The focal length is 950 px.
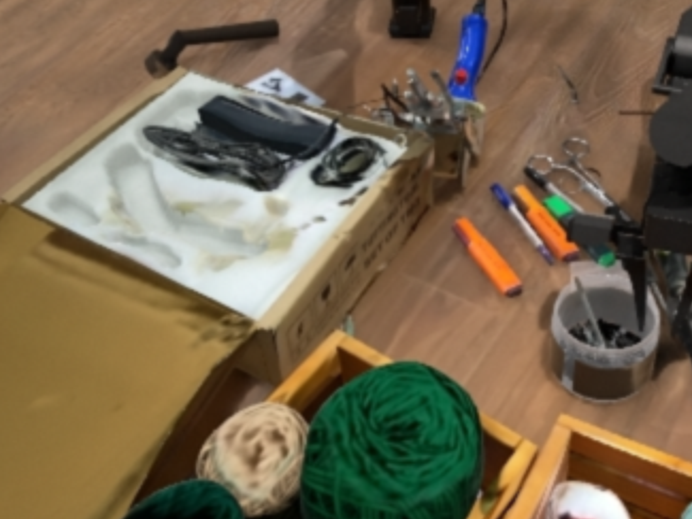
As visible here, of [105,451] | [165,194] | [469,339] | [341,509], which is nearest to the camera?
[341,509]

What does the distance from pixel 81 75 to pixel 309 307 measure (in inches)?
26.23

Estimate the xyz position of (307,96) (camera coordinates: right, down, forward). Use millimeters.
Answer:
(-53, -225, 1302)

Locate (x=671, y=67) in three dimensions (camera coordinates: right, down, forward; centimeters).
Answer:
(29.3, -17.3, 84.1)

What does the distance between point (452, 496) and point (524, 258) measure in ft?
1.321

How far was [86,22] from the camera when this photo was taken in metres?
1.513

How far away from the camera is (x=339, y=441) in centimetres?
74.2

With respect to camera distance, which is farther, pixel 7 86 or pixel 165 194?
pixel 7 86

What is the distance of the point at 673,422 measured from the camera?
0.894m

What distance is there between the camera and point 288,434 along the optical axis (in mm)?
761

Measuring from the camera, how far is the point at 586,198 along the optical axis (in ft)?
3.646

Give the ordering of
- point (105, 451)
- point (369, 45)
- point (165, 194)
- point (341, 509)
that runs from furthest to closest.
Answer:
1. point (369, 45)
2. point (165, 194)
3. point (105, 451)
4. point (341, 509)

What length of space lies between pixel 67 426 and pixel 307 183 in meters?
0.363

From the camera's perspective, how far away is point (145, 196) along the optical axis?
1126 millimetres

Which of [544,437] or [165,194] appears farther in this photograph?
[165,194]

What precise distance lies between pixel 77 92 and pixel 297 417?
79.4cm

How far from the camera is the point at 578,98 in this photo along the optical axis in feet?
4.072

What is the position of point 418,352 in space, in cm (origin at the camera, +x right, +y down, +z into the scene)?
(7.5, 9.6, 98.5)

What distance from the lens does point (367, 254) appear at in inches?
40.36

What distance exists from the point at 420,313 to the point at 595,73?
1.569ft

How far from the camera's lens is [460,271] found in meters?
1.056

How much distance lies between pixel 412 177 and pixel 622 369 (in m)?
0.317
